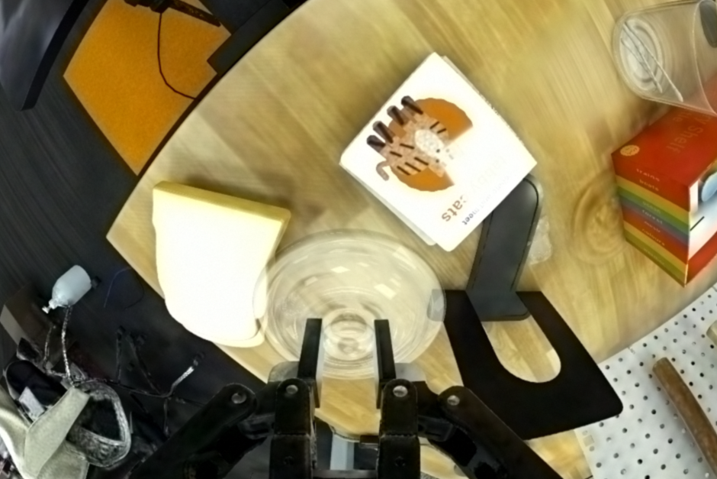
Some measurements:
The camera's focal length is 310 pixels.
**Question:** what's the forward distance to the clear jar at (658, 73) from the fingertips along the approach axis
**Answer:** Around 2.2 inches to go.

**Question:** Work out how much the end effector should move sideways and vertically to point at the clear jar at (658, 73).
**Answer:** Correction is 8.9 inches to the right and 6.2 inches up.

